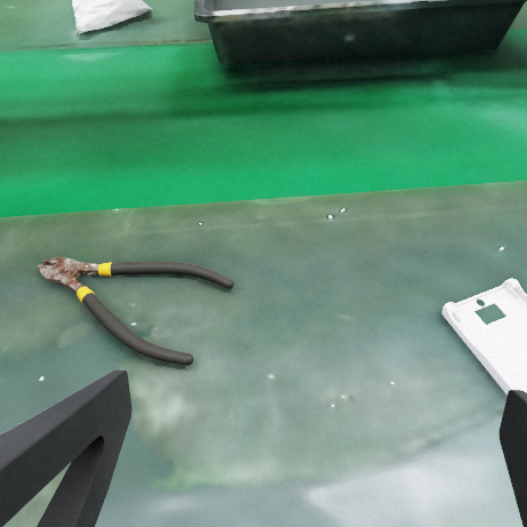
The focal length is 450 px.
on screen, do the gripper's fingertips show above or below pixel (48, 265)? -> Below.
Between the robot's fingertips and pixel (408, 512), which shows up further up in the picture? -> The robot's fingertips.
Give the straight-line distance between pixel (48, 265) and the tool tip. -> 31.7cm.
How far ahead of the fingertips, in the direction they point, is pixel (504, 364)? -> 17.8cm.
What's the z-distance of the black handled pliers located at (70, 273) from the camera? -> 35.5cm.
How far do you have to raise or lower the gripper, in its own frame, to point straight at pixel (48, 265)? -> 9.2cm down.
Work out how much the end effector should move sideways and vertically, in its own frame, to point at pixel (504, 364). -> 13.4cm right, 12.8cm down.
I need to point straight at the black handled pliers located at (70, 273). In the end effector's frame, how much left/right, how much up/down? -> 18.8cm left, 9.4cm down.
